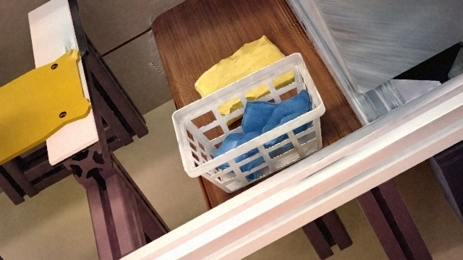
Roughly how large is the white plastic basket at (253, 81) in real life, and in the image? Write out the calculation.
True size ≈ 14.9 cm
Edge pixels: (182, 161), (319, 95)
Size in the image = √((319 - 182)² + (161 - 95)²) = 152 px
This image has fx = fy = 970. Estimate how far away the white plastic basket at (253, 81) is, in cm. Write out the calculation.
Depth = focal length · true size / size in the image = 970 · 14.9 / 152 = 95.1 cm
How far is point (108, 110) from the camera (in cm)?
130.1
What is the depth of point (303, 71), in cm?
97.3
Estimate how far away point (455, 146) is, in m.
0.896
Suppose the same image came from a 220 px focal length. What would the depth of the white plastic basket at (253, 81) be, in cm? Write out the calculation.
Depth = focal length · true size / size in the image = 220 · 14.9 / 152 = 21.6 cm
